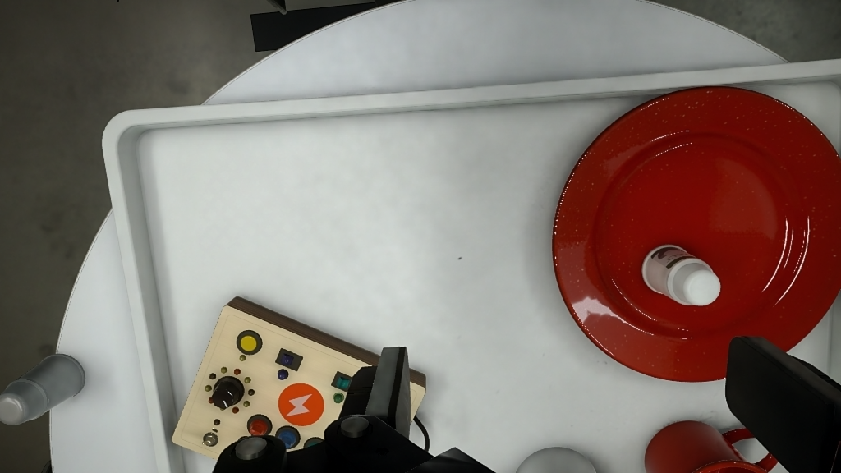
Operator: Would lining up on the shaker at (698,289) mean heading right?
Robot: yes
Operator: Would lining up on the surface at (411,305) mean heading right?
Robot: no
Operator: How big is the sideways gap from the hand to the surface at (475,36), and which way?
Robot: Estimate: 0.4 centimeters left.
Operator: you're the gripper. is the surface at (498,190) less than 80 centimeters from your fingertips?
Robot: yes
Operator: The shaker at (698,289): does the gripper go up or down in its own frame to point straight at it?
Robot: It's down.
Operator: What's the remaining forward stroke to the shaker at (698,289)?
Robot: Still 27.0 centimeters.
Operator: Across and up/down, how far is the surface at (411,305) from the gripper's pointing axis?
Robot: Go 5.8 centimeters left and 10.9 centimeters down.
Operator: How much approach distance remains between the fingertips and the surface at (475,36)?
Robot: That'd be 35.5 centimeters.
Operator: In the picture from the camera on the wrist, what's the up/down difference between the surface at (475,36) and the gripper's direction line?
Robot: Move 12.8 centimeters up.
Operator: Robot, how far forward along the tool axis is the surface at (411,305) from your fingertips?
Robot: Around 33.6 centimeters to go.
